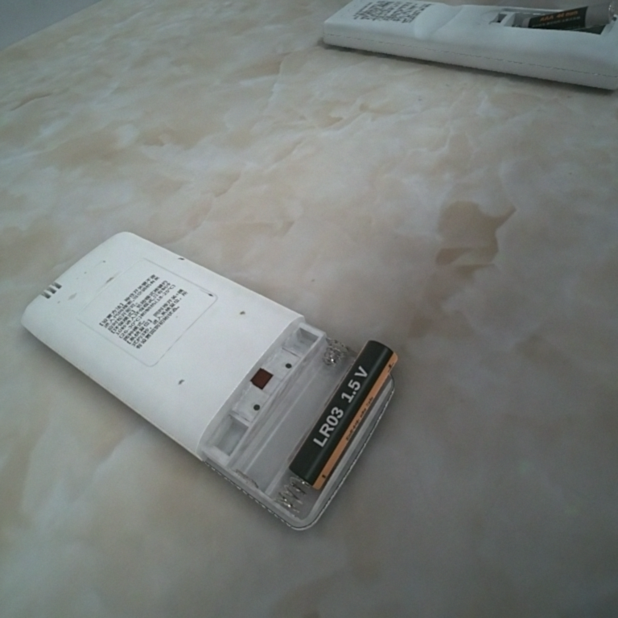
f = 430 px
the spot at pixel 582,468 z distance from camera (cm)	11.7
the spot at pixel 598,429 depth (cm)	12.3
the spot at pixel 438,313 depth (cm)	15.3
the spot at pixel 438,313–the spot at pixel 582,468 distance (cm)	6.2
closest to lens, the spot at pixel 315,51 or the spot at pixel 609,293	spot at pixel 609,293
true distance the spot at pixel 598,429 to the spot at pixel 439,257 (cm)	7.8
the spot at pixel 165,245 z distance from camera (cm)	19.2
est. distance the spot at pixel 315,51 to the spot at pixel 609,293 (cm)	24.6
